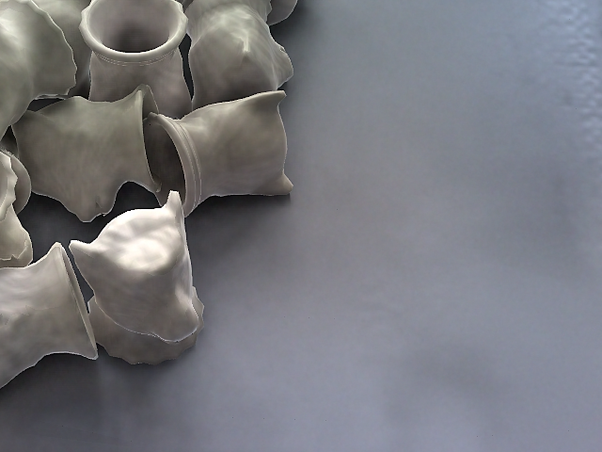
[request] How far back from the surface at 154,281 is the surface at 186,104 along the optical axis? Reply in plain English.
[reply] It's 2.2in deeper.
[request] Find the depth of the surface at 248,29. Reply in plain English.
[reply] 11.8in.
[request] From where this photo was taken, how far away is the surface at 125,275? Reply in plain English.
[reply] Looks like 9.7in.
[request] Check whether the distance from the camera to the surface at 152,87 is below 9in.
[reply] No.
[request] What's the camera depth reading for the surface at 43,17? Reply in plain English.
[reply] That's 10.8in.
